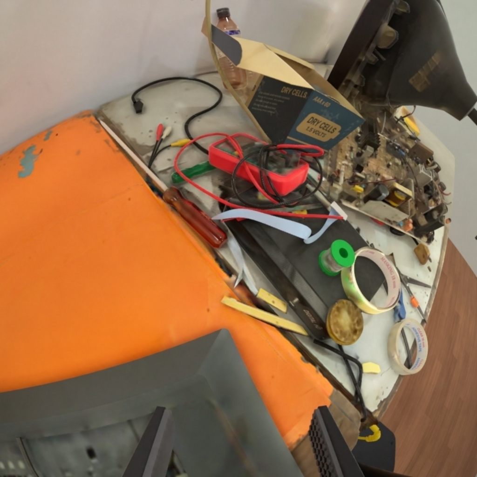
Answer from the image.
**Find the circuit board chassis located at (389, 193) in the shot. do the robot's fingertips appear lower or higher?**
lower

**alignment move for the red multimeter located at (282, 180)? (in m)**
right by 0.051, up by 0.134

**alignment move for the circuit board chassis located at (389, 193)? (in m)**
right by 0.262, up by 0.131

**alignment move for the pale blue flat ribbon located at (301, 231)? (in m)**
right by 0.057, up by 0.081

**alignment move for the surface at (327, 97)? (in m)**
right by 0.131, up by 0.271

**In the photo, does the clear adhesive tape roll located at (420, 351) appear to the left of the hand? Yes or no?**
no

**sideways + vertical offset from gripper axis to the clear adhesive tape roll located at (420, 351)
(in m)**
right by 0.287, down by 0.114

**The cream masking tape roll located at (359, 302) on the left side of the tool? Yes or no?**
no

